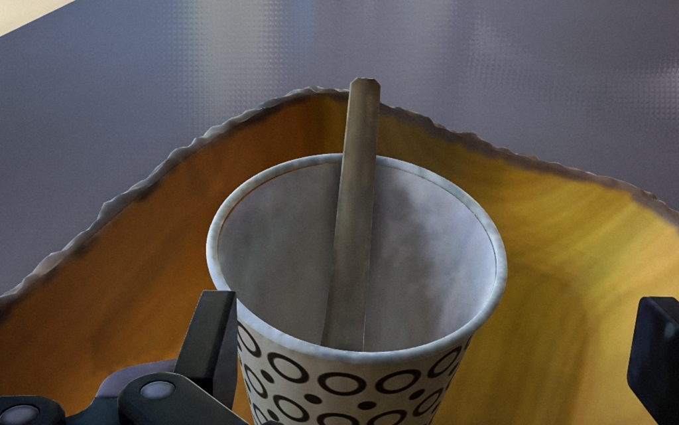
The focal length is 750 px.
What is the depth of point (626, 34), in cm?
62.8
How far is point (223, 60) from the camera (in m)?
0.55
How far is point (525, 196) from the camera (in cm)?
38.3
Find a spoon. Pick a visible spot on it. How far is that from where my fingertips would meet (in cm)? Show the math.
Where the fingertips would meet: at (426, 311), depth ~ 17.3 cm
Spoon: at (350, 309), depth ~ 25.9 cm
Forward = object depth - fingertip depth = 25.9 - 17.3 = 8.6 cm
Right of the fingertips ~ -1.6 cm
Down from the fingertips ~ 1.1 cm
Distance = sqrt(forward**2 + right**2 + down**2) = sqrt(8.6**2 + (-1.6)**2 + 1.1**2) = 8.8 cm
